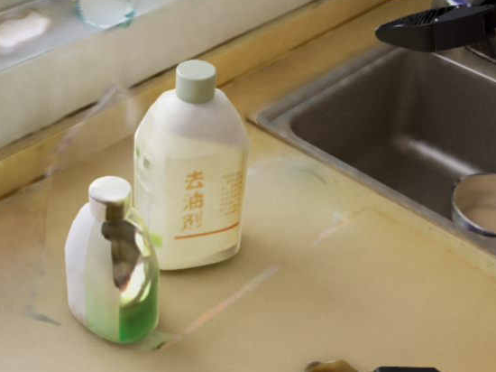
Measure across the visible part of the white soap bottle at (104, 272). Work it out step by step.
True size ≈ 8.7 cm
Opposite edges: (66, 272), (159, 272)
Size in pixels = 159 - 66 = 93 px
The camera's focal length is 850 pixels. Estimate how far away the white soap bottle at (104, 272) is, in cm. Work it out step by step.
Depth = focal length * true size / size in pixels = 850 * 8.7 / 93 = 79.5 cm
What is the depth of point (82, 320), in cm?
78.8
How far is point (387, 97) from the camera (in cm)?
130.0
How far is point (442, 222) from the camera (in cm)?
95.0
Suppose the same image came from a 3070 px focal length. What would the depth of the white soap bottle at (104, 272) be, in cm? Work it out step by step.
Depth = focal length * true size / size in pixels = 3070 * 8.7 / 93 = 287.2 cm
